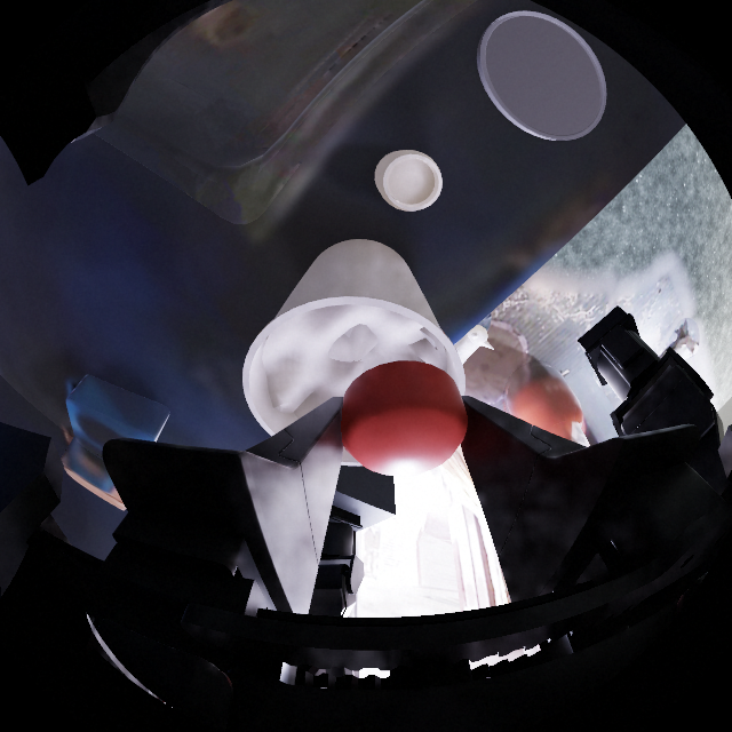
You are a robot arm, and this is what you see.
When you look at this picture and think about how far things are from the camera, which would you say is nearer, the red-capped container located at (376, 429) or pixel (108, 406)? red-capped container located at (376, 429)
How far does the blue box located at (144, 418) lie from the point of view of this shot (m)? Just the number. 0.324
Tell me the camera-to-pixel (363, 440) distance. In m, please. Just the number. 0.094
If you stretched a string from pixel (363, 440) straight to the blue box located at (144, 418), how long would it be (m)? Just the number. 0.362
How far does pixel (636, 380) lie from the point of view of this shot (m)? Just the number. 0.198
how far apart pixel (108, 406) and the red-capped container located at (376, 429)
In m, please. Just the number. 0.400
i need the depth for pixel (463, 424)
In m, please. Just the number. 0.094
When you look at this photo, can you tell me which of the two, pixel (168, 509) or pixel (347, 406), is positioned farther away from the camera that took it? pixel (347, 406)
